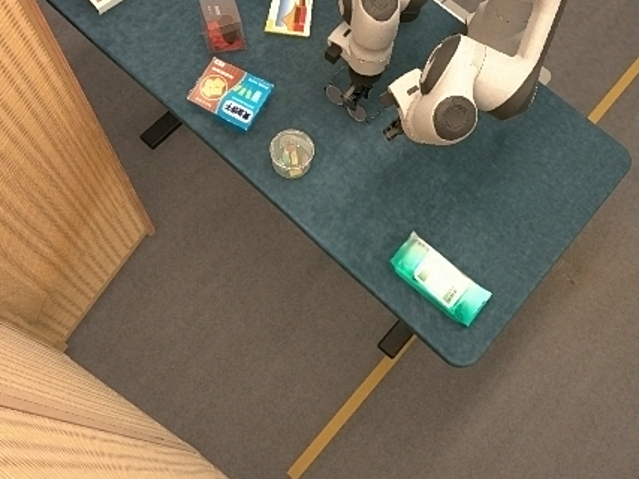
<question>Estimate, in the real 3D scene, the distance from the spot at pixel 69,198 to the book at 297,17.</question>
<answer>2.4 feet</answer>
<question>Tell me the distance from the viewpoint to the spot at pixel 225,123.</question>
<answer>4.9 feet</answer>
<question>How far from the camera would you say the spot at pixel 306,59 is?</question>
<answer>5.2 feet</answer>
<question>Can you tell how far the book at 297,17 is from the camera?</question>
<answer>5.3 feet</answer>
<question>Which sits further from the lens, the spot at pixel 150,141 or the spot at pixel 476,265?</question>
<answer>The spot at pixel 150,141</answer>
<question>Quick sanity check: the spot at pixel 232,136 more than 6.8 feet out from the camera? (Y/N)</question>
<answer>N</answer>
